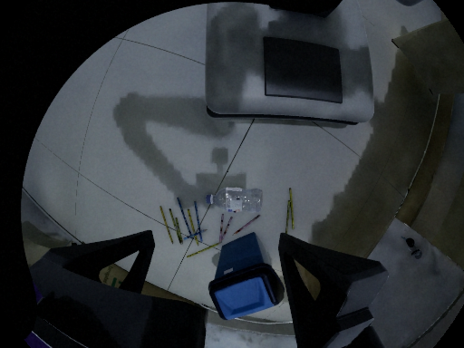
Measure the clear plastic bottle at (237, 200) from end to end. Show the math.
True size ~ 17.5 cm
Edge pixels: (210, 200), (262, 200)
Apparent size = 262 - 210 = 52 px
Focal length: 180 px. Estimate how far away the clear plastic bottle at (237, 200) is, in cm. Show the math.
Depth = focal length * true size / apparent size = 180 * 17.5 / 52 = 60.6 cm
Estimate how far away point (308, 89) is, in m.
0.362
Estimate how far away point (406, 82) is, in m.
0.502
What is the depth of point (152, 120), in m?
0.577
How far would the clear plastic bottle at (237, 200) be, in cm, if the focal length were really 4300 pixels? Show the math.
Depth = focal length * true size / apparent size = 4300 * 17.5 / 52 = 1447.1 cm
